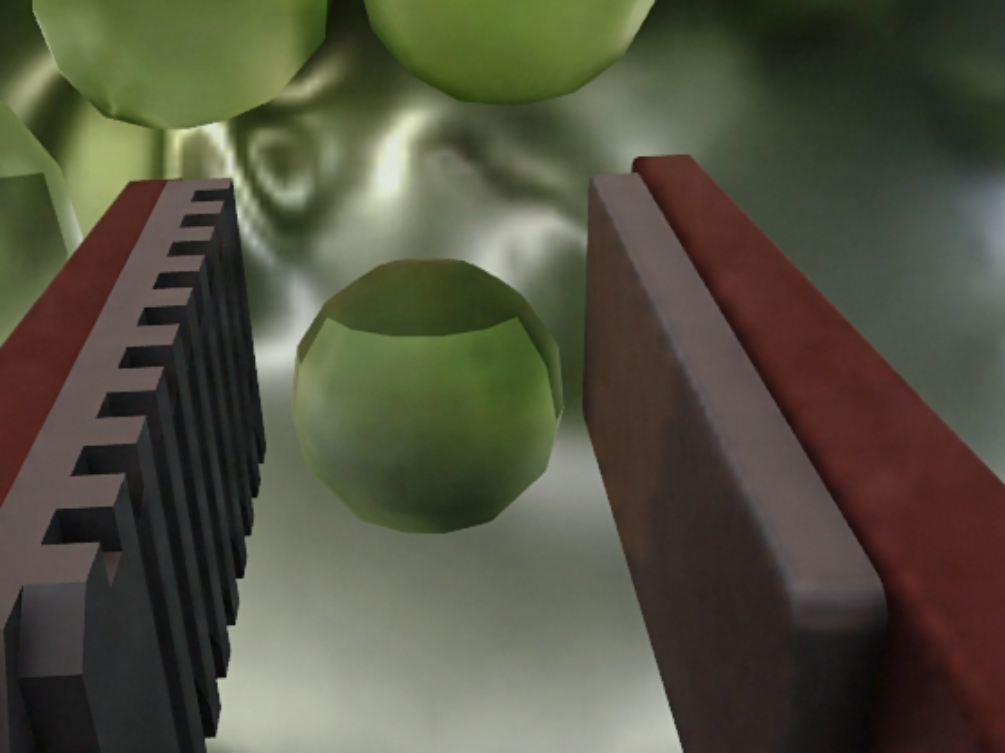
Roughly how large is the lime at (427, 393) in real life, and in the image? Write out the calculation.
Real span ≈ 2.0 cm
Edges: (427, 259), (427, 533)
Apparent span = 533 − 259 = 274 px
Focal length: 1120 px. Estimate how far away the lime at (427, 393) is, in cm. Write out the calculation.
Depth = focal length × real span ÷ apparent span = 1120 × 2.0 ÷ 274 = 8.2 cm
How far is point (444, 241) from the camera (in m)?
0.087
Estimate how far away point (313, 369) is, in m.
0.081
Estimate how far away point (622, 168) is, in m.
0.087
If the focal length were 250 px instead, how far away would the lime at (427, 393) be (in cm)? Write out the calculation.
Depth = focal length × real span ÷ apparent span = 250 × 2.0 ÷ 274 = 1.8 cm
